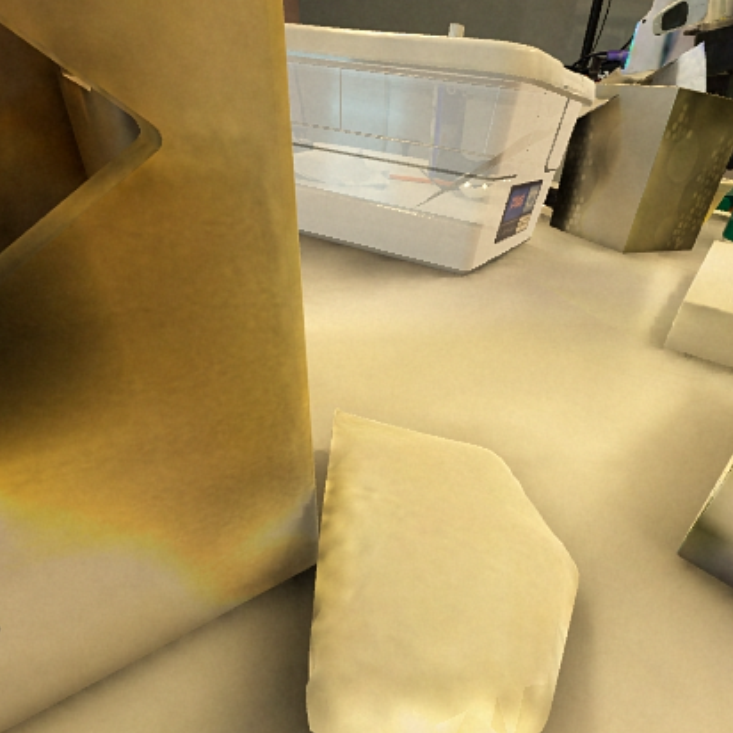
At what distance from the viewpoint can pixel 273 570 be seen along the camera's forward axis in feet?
0.334

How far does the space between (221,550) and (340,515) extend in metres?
0.026

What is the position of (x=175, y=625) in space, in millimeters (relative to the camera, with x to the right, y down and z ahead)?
(-38, 53, 93)

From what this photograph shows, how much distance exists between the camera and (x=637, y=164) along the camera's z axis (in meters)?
0.393

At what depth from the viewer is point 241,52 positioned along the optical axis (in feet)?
0.204

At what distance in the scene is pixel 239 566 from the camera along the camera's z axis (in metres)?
0.096

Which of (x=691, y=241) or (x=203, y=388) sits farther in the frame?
(x=691, y=241)

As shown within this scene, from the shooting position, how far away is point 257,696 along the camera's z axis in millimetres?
84

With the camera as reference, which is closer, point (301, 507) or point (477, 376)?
point (301, 507)

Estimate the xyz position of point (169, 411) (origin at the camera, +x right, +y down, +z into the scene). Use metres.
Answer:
(-0.029, 0.008, 0.075)

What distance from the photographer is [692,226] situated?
1.431 feet

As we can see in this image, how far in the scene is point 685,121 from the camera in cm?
37.2

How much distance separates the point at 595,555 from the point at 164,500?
10.4cm

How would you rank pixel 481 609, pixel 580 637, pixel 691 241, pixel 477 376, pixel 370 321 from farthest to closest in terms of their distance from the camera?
pixel 691 241
pixel 370 321
pixel 477 376
pixel 580 637
pixel 481 609

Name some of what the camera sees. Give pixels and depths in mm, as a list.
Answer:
- clear plastic bin [452,177]: 288 mm
- grey tissue box [648,180]: 386 mm

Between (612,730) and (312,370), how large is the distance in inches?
6.20

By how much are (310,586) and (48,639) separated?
47 mm

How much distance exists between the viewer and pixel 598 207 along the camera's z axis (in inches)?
17.18
